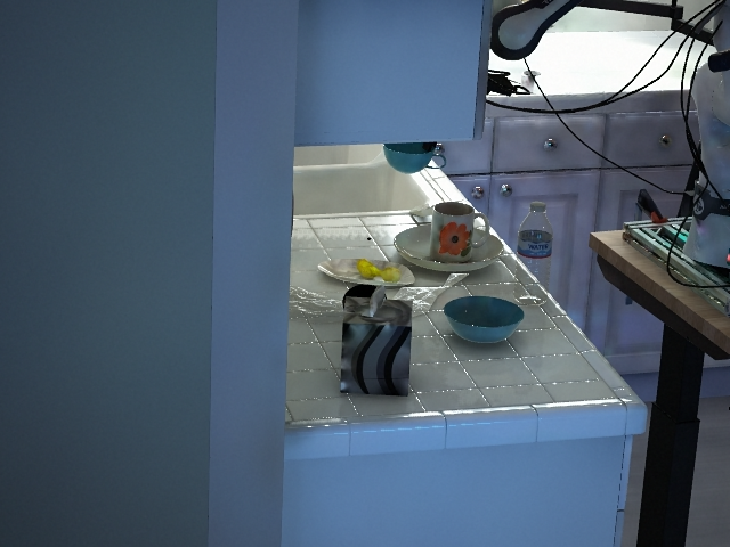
**How far does the white mug at pixel (456, 218) lie from the point of view of this shot, in feet? Use a full sentence.**
The camera's distance to the white mug at pixel (456, 218) comes out to 12.0 feet.

**Who is nearer to the camera, the blue cup at pixel (415, 158) or point (217, 401)? Use a full sentence.**
Of the blue cup at pixel (415, 158) and point (217, 401), the one in front from the camera's view is point (217, 401).

**how far between the clear plastic wrap at pixel (423, 295) and the white mug at pixel (456, 218)
Measure in feet. Reply in plain English.**
Straight-line distance, the clear plastic wrap at pixel (423, 295) to the white mug at pixel (456, 218): 0.7 feet.

**Between the blue cup at pixel (415, 158) and the tissue box at pixel (368, 348), how far is it, in feet? Use a full sentence.**
The actual distance between the tissue box at pixel (368, 348) and the blue cup at pixel (415, 158) is close to 2.1 feet.

**between the cabinet door at pixel (486, 21) and the blue bowl at pixel (470, 310) which is further from camera
Use a full sentence.**
Of the cabinet door at pixel (486, 21) and the blue bowl at pixel (470, 310), the more distant from the viewpoint is the blue bowl.

**How far is the clear plastic wrap at pixel (423, 295) from where the picture was taken, in feet? Use a full sentence.**
Looking through the camera, the clear plastic wrap at pixel (423, 295) is about 11.6 feet away.

**Give me the direct distance from the white plate at pixel (415, 251) to point (489, 197). Measure in feet. Use a full sentence.**
The distance from the white plate at pixel (415, 251) to point (489, 197) is 3.9 feet.

**Say the depth of the water bottle at pixel (536, 283). Measure in feet. Use a full sentence.**
The water bottle at pixel (536, 283) has a depth from the camera of 11.5 feet.

